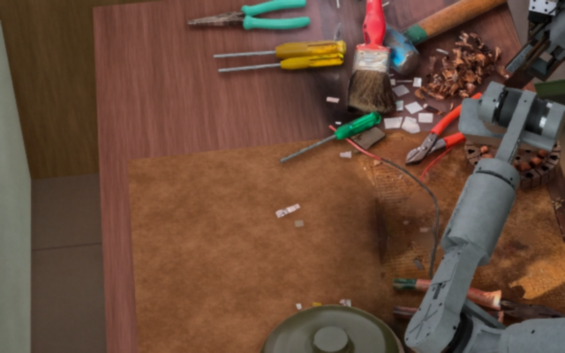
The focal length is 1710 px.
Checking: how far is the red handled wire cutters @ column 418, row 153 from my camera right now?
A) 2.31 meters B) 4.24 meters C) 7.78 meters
A

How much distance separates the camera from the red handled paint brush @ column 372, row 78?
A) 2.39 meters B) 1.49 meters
A

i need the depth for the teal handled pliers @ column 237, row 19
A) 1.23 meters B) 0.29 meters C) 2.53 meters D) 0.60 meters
C

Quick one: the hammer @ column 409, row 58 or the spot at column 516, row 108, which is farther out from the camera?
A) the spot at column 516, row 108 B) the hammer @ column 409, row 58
B

